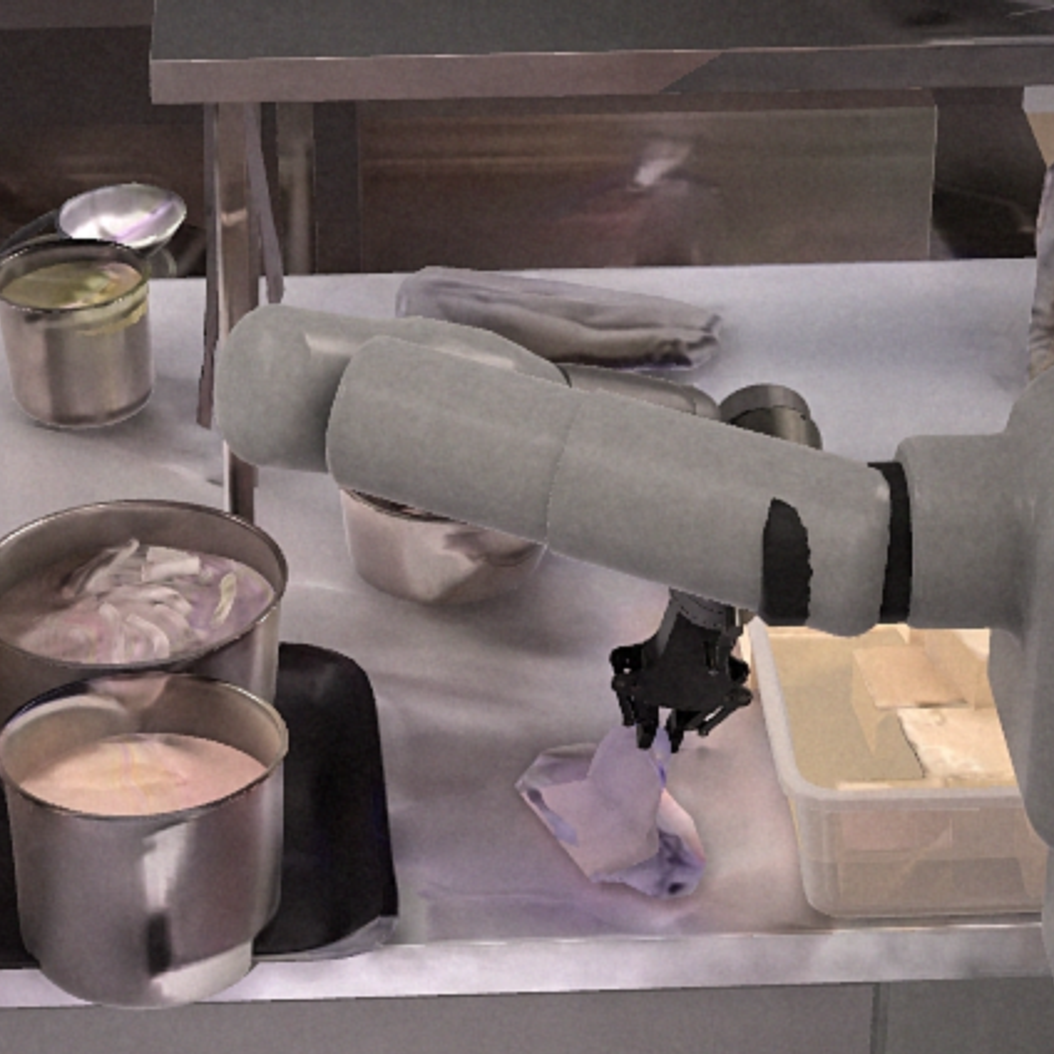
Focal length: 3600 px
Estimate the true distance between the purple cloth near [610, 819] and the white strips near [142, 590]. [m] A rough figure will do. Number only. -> 0.3
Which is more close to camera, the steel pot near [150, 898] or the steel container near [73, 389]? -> steel pot
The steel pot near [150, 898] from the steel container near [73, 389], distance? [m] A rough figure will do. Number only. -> 0.7
